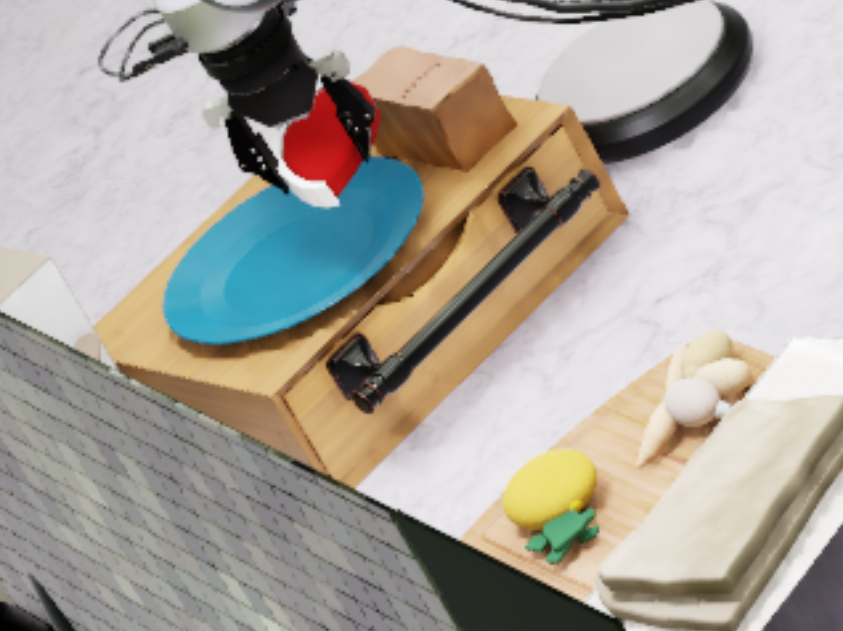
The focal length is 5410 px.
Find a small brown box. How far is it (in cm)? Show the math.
Pixel: (454, 128)
Opposite edges: (423, 161), (446, 55)
Size in the image = √((446 - 423)² + (161 - 55)²) = 108 px
Real size ≈ 9.6 cm
Distance = focal length × real size / size in the image = 5410 × 9.6 / 108 = 480.9 cm
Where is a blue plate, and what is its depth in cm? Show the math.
Pixel: (332, 250)
Opposite edges: (167, 325), (418, 175)
Size in the image = √((418 - 167)² + (325 - 175)²) = 292 px
Real size ≈ 25.9 cm
Distance = focal length × real size / size in the image = 5410 × 25.9 / 292 = 479.9 cm
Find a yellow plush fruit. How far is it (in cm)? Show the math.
Pixel: (531, 494)
Opposite edges: (519, 526), (595, 479)
Size in the image = √((595 - 519)² + (526 - 479)²) = 89 px
Real size ≈ 7.4 cm
Distance = focal length × real size / size in the image = 5410 × 7.4 / 89 = 449.8 cm
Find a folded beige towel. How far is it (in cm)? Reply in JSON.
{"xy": [770, 462], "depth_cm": 389.6}
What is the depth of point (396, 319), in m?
4.723
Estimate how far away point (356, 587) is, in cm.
388.7
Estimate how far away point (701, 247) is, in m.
4.775
